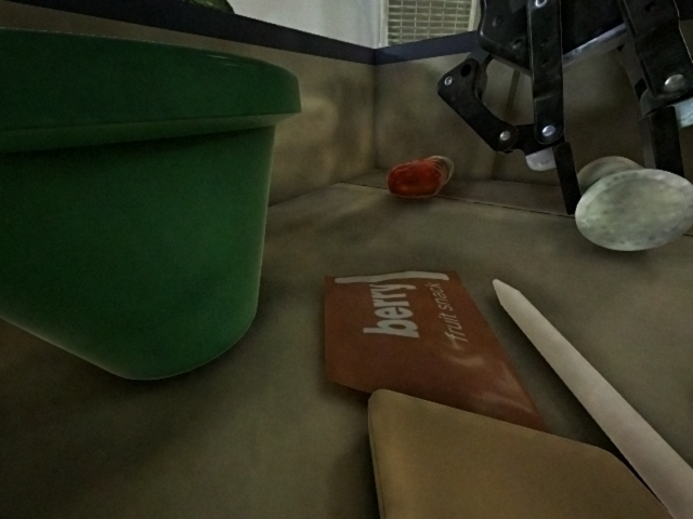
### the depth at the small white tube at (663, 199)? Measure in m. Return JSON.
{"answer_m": 0.098}

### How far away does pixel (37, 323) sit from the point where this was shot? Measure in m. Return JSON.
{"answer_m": 0.045}

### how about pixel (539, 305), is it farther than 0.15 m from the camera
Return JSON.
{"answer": false}

